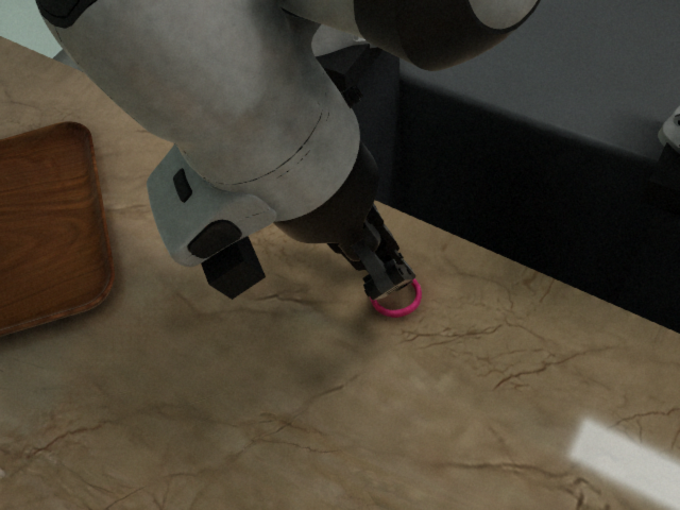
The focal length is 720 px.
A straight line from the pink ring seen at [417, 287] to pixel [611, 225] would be 37 centimetres long.
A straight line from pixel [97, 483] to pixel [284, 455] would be 13 centimetres long.
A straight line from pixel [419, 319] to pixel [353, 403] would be 8 centimetres long.
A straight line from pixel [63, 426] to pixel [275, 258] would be 21 centimetres long.
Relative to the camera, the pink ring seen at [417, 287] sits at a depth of 57 centimetres.
